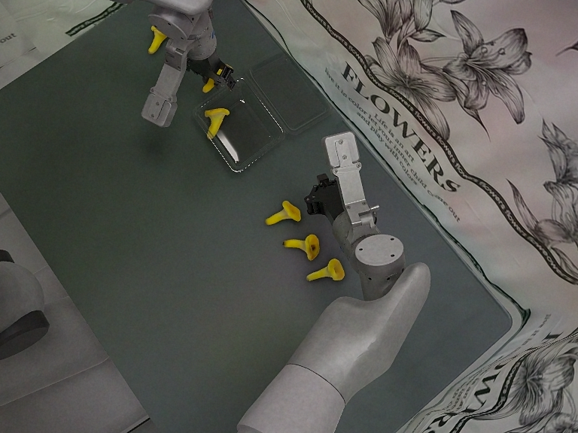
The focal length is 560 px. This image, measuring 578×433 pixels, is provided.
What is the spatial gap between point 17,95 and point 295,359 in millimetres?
844

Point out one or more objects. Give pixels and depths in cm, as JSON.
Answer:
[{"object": "yellow mushroom", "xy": [286, 213], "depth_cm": 103.3}, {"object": "clear plastic box", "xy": [269, 98], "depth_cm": 108.9}]

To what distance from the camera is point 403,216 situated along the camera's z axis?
1.053 m

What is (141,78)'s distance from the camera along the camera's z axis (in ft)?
3.691

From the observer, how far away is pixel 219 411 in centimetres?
96.4

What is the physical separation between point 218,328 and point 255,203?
0.240m

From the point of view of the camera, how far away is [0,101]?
1.112m

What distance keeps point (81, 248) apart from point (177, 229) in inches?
6.99

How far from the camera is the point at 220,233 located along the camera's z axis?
1.044 m

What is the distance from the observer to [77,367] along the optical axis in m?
1.258

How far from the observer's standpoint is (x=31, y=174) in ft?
3.522

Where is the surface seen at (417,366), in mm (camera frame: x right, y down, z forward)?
(224, 262, 984)

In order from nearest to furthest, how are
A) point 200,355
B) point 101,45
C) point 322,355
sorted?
point 322,355, point 200,355, point 101,45

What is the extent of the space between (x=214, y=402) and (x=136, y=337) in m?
0.178

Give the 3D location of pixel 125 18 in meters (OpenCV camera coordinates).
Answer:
(-0.337, -0.408, 1.160)

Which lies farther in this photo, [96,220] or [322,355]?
[96,220]

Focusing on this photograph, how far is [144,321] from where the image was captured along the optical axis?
1.003m

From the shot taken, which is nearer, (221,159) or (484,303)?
(484,303)
